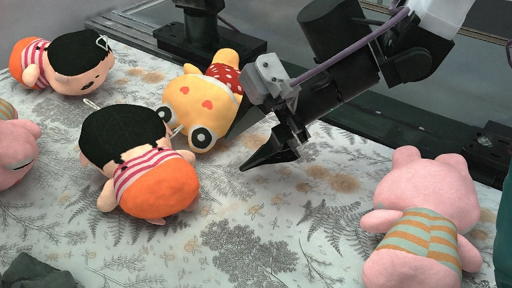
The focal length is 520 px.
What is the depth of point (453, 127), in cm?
81.8
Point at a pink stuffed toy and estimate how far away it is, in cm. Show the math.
Location: (413, 215)
Edge pixels: (363, 216), (479, 216)
Apparent size = 479 − 363 = 116 px
Physical size ≈ 12.9 cm
Distance = focal length × physical size ÷ apparent size = 520 × 12.9 ÷ 116 = 57.8 cm
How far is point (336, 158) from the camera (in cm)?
74.4
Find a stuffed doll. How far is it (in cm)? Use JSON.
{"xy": [169, 190], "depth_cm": 59.8}
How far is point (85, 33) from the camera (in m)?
0.833
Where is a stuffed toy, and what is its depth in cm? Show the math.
Location: (73, 72)
Edge pixels: (10, 72), (113, 57)
Apparent size = √((113 − 10)² + (72 − 57)²) = 104 px
Physical size ≈ 16.9 cm
Distance = focal length × physical size ÷ apparent size = 520 × 16.9 ÷ 104 = 84.5 cm
